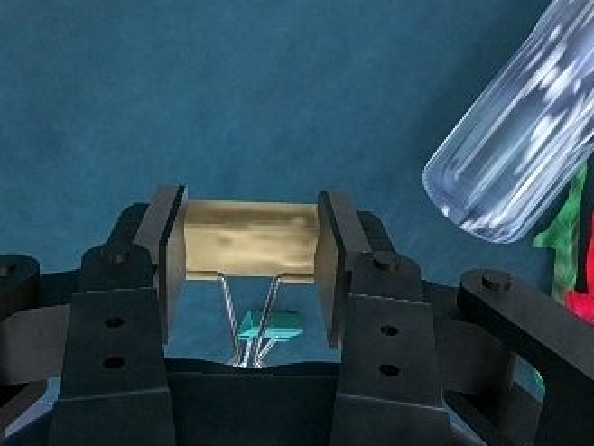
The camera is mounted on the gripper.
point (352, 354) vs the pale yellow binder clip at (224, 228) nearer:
point (352, 354)
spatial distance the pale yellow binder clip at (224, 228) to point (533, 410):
7.7 cm
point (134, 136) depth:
27.6 cm
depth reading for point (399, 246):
37.1 cm
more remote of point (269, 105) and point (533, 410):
point (269, 105)
